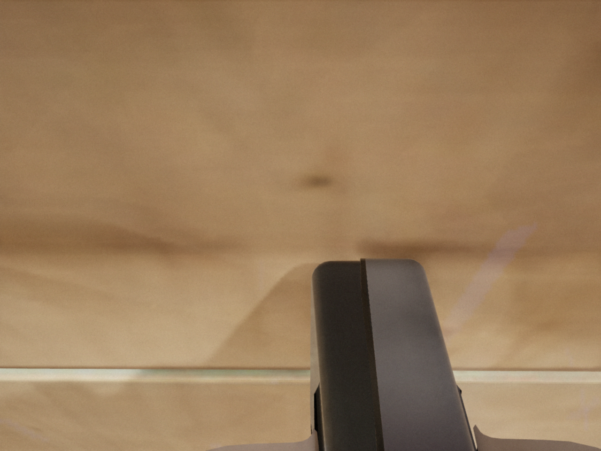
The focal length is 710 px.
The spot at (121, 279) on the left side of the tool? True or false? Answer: True
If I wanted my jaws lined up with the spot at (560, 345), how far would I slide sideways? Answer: My estimate is 3.5 centimetres right.
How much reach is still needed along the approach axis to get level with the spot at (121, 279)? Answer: I'd say 1.1 centimetres.
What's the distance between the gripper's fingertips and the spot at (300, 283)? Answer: Around 1.4 centimetres, I'd say.
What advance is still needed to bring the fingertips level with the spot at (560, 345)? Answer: About 2.9 centimetres along the axis.
